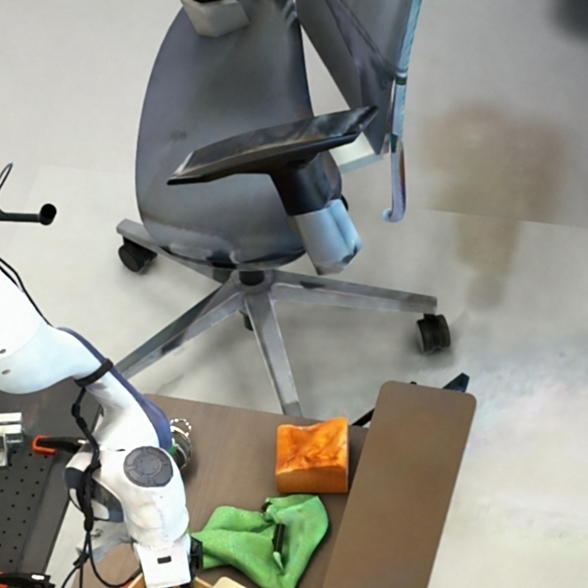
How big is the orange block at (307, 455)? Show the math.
True size ≈ 11.6 cm
Opposite edges: (276, 455), (348, 455)
Apparent size = 348 - 276 = 72 px
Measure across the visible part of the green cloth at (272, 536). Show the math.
True size ≈ 16.7 cm
Opposite edges: (212, 515), (312, 551)
Apparent size = √((312 - 212)² + (551 - 515)²) = 106 px
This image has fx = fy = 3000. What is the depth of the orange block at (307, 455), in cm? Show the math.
Depth = focal length × true size / apparent size = 3000 × 11.6 / 72 = 483.3 cm
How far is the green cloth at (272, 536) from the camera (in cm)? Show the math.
Depth = focal length × true size / apparent size = 3000 × 16.7 / 106 = 472.6 cm
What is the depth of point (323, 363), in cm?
566.6
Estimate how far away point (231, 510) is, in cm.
457.6
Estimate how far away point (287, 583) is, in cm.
449.9
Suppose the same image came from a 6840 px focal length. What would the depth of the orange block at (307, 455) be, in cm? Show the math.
Depth = focal length × true size / apparent size = 6840 × 11.6 / 72 = 1102.0 cm
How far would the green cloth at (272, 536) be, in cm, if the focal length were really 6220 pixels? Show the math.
Depth = focal length × true size / apparent size = 6220 × 16.7 / 106 = 979.9 cm
